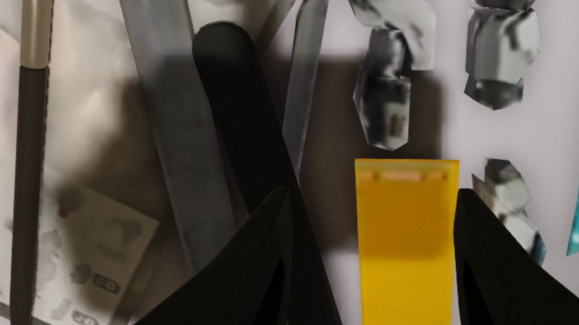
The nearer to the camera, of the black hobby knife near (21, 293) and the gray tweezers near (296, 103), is the gray tweezers.
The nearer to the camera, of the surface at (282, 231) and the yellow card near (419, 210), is the surface at (282, 231).
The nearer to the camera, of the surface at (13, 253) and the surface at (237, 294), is the surface at (237, 294).
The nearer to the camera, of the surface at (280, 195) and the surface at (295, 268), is the surface at (280, 195).
